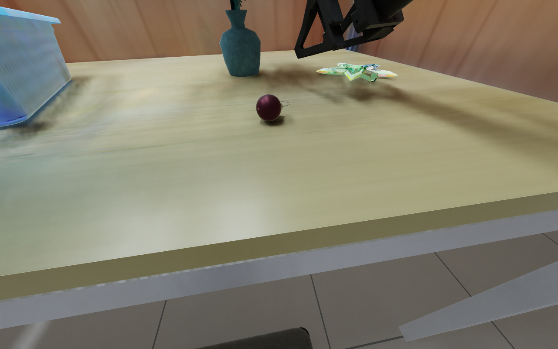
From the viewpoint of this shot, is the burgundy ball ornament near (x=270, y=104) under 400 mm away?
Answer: Yes
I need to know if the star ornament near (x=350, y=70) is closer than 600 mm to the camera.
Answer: Yes
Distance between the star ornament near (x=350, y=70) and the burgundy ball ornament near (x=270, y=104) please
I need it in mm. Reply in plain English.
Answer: Straight line: 248 mm.
